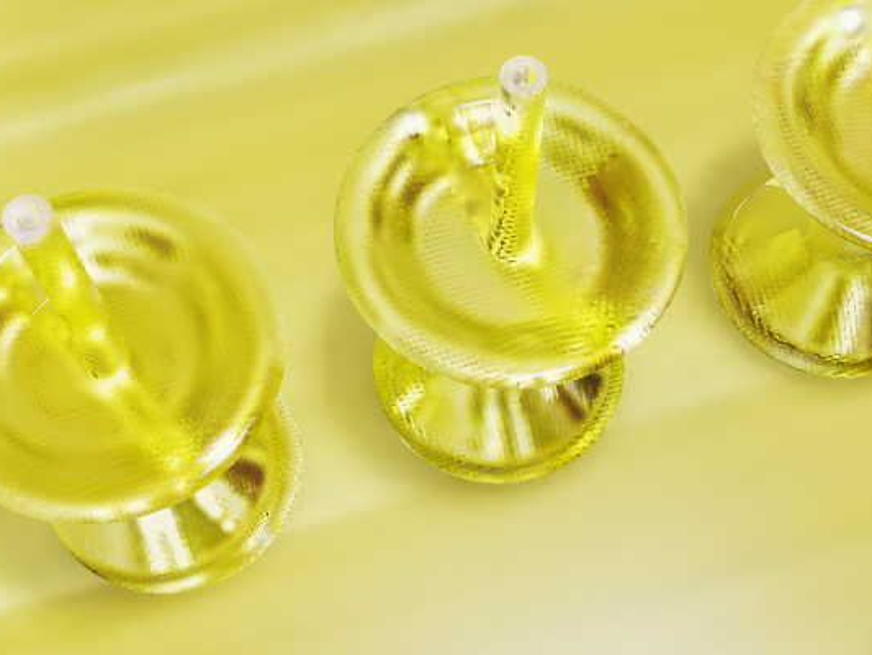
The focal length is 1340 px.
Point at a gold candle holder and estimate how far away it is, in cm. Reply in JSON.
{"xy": [169, 382], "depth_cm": 27.1}
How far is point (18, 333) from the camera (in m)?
0.275
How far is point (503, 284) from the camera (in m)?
0.279
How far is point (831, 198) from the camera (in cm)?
27.9
